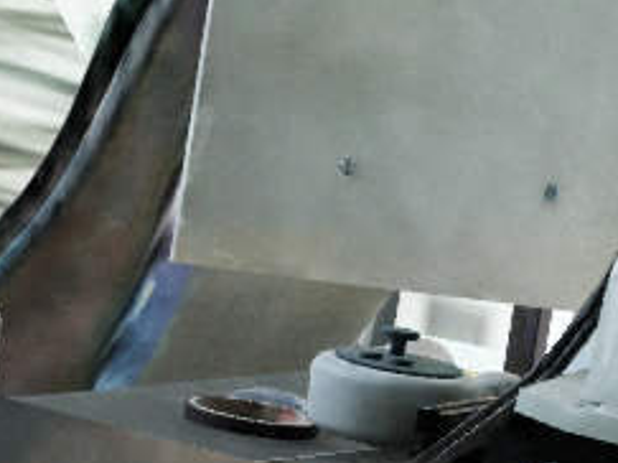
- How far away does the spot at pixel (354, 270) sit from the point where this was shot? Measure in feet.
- about 9.9 feet
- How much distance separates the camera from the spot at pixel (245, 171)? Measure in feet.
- about 9.8 feet
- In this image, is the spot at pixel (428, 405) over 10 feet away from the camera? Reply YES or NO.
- NO
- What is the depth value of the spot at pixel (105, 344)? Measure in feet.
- about 12.3 feet
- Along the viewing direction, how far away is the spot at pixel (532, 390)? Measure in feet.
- about 7.4 feet
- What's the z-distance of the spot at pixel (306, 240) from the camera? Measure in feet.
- about 9.9 feet
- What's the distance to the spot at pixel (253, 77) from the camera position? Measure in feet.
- about 9.8 feet
